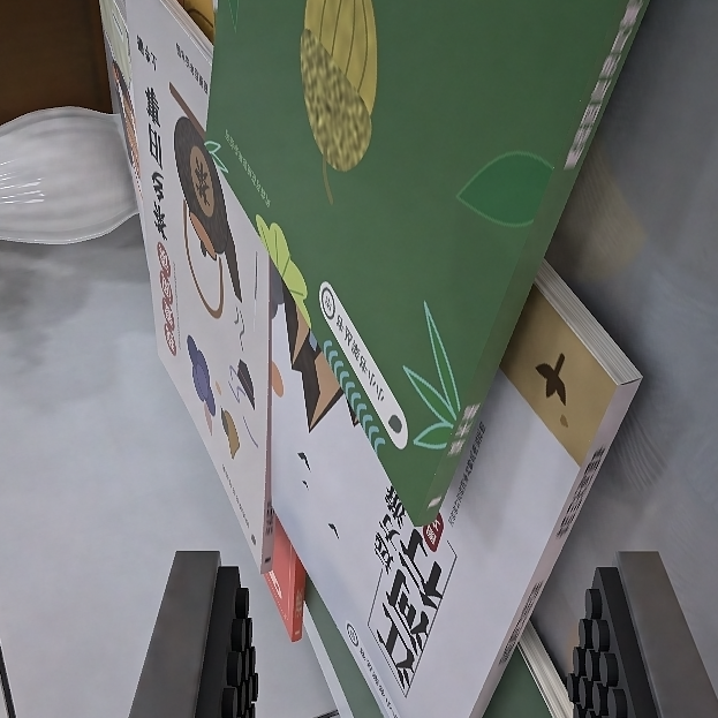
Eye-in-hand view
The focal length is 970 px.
As for the surface at (281,314) and the white book at (212,251), the farther away is the white book at (212,251).
In this photo, of the green book at (401,47) and the surface at (671,632), the one closer to the camera is the surface at (671,632).
Of the surface at (518,163) and the surface at (249,527), nearest the camera position is the surface at (518,163).
